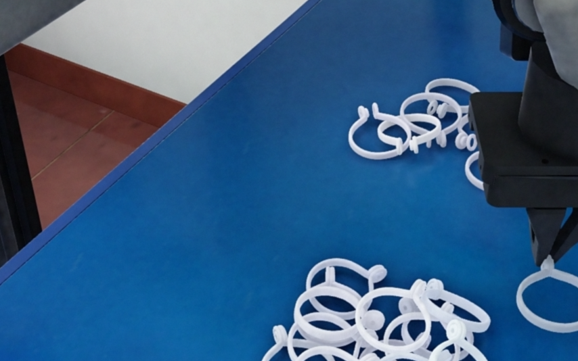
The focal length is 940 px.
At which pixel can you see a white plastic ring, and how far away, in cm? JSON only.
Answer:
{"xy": [413, 117], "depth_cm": 74.0}

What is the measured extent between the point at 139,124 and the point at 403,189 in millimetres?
1384

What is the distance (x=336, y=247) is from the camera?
64.0 cm

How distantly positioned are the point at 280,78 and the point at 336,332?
0.30 m

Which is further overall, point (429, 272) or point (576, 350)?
point (429, 272)

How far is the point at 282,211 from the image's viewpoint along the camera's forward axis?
66.8 cm

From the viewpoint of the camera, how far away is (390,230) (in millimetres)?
653

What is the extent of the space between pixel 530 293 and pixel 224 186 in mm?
228

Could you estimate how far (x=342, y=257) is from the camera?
0.63 metres

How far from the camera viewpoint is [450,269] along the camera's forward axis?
0.62m

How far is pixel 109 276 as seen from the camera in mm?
619

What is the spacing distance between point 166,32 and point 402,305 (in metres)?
1.33

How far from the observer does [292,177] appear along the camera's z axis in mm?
696

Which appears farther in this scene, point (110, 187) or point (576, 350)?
point (110, 187)

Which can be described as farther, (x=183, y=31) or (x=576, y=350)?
(x=183, y=31)

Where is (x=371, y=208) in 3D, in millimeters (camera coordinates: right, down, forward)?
(58, 20, 670)

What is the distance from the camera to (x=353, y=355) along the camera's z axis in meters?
0.55

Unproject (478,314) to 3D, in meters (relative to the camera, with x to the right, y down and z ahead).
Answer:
(0.118, 0.084, 0.588)
